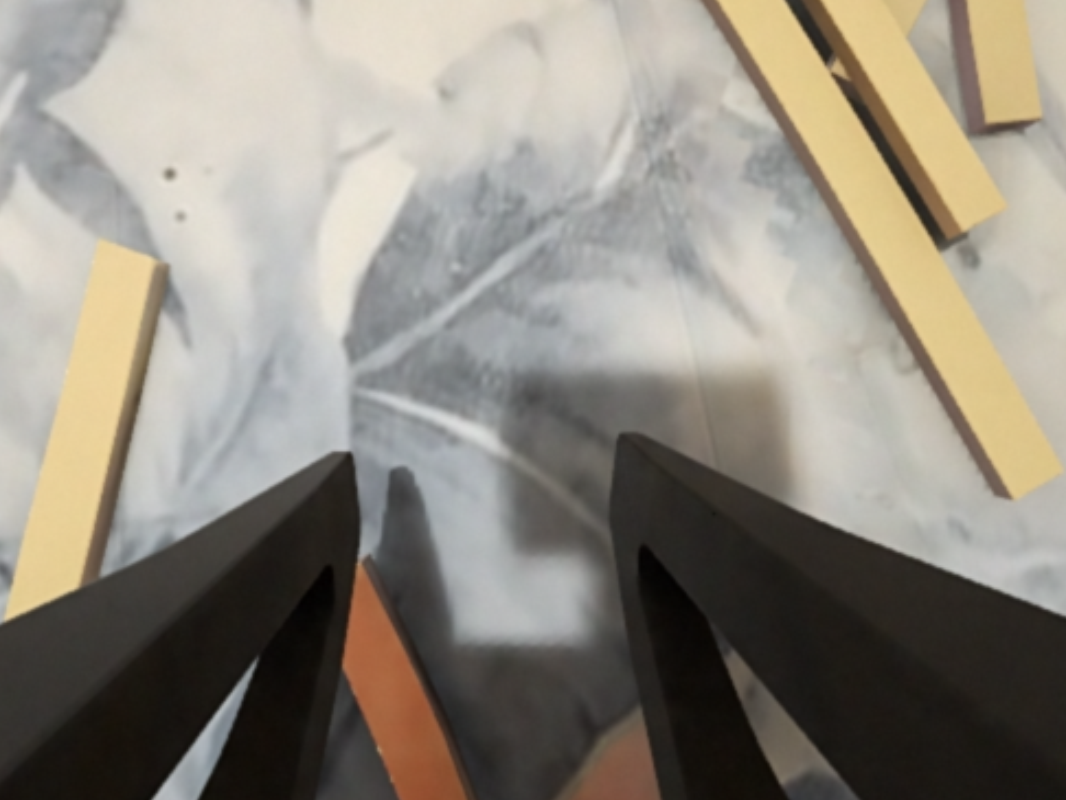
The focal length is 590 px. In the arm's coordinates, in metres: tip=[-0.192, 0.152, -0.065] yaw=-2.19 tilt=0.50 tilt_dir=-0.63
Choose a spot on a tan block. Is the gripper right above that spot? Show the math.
Tan block: at (981, 29)
Spot straight below the gripper: (482, 459)
Gap right in the image ≈ 0.089 m
Gap up in the image ≈ 0.077 m
Image right, in the arm's axes = (cos(yaw), sin(yaw)) = (cos(-2.19), sin(-2.19)) = (-0.580, -0.814)
Image up, in the arm's axes = (-sin(yaw), cos(yaw)) = (0.814, -0.580)
Move = gap right · image right + gap up · image up = 0.089 · (-0.580, -0.814) + 0.077 · (0.814, -0.580) = (0.011, -0.117) m
New position = tip + move = (-0.192, 0.152) + (0.011, -0.117) = (-0.181, 0.035) m
Distance to move = √(0.011² + (-0.117)²) = 0.118 m
Lined up (within 0.02 m)? 0.118 ≥ 0.02, so no
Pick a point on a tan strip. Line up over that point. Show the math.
Tan strip: at (115, 290)
Spot straight below the gripper: (482, 459)
Gap right in the image ≈ -0.063 m
Gap up in the image ≈ 0.030 m
Image right, in the arm's axes = (cos(yaw), sin(yaw)) = (cos(-2.19), sin(-2.19)) = (-0.580, -0.814)
Image up, in the arm's axes = (-sin(yaw), cos(yaw)) = (0.814, -0.580)
Move = gap right · image right + gap up · image up = -0.063 · (-0.580, -0.814) + 0.030 · (0.814, -0.580) = (0.061, 0.034) m
New position = tip + move = (-0.192, 0.152) + (0.061, 0.034) = (-0.131, 0.186) m
Distance to move = √(0.061² + 0.034²) = 0.070 m
Lined up to begin with (within 0.02 m)? 0.070 ≥ 0.02, so no
